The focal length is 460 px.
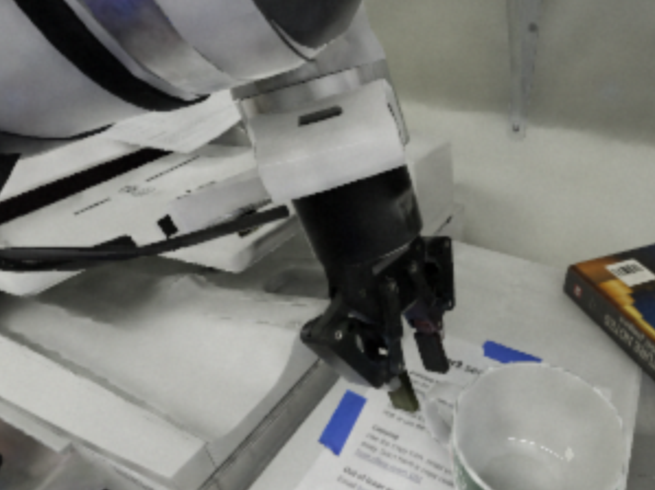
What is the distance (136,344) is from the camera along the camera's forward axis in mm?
506

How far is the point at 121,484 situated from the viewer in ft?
1.454

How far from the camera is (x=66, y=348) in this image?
519 millimetres

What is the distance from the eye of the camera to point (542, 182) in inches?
27.41

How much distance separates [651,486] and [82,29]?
535mm

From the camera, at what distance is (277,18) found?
0.160 meters

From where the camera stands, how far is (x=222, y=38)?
16.5 cm

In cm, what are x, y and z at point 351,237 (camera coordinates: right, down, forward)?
(2.0, -0.3, 27.1)

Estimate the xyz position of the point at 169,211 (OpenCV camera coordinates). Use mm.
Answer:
(-80, -17, 305)

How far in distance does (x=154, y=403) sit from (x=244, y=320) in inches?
3.88

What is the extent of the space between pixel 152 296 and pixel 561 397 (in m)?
0.440

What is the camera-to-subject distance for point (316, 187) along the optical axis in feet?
0.695

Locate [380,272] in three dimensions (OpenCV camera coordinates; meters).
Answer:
(0.040, 0.019, 0.298)

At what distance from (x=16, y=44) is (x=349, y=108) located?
0.115 m

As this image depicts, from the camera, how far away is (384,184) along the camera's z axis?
0.265m

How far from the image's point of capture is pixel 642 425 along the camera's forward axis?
431mm
